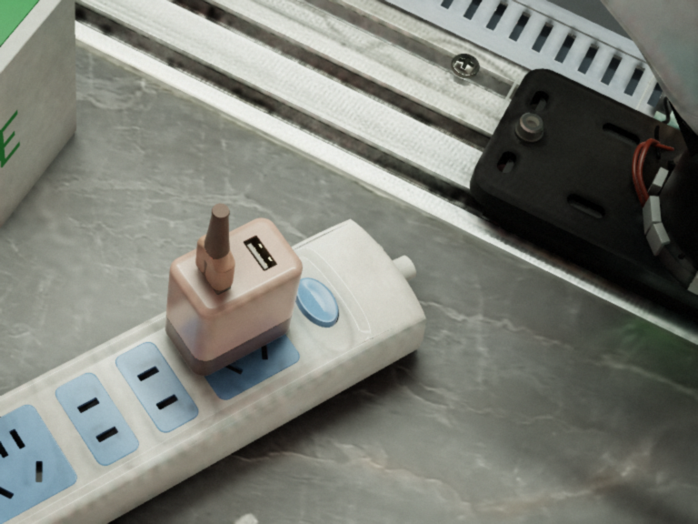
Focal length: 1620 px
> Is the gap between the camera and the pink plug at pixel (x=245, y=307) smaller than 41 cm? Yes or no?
No.
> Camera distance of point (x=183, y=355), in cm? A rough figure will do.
About 57 cm.
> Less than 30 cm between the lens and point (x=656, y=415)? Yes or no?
No.
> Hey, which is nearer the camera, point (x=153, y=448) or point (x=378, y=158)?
Point (x=153, y=448).
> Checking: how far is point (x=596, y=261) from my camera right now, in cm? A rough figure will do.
About 65 cm.
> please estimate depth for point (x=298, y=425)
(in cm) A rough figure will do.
About 60 cm.
